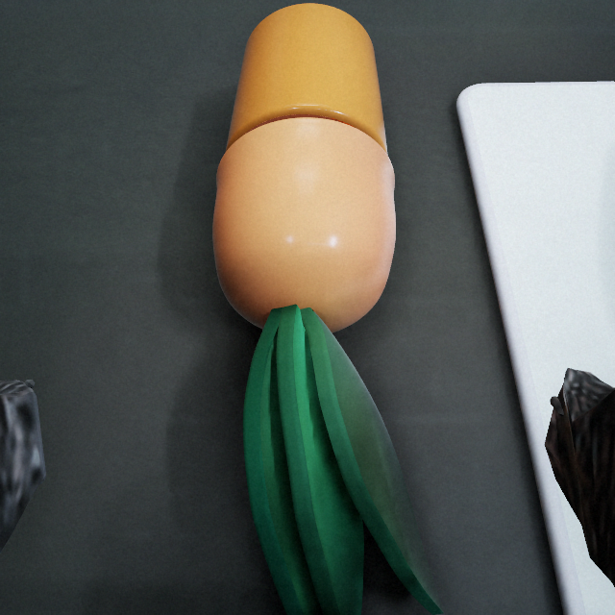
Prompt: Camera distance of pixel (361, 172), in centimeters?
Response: 11.9

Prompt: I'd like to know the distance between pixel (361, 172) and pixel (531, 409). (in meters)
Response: 0.059

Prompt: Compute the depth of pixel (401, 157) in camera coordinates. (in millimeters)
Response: 171

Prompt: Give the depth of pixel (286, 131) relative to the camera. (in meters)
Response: 0.121

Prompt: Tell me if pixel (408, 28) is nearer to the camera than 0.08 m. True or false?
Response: false

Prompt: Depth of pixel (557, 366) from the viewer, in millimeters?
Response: 130

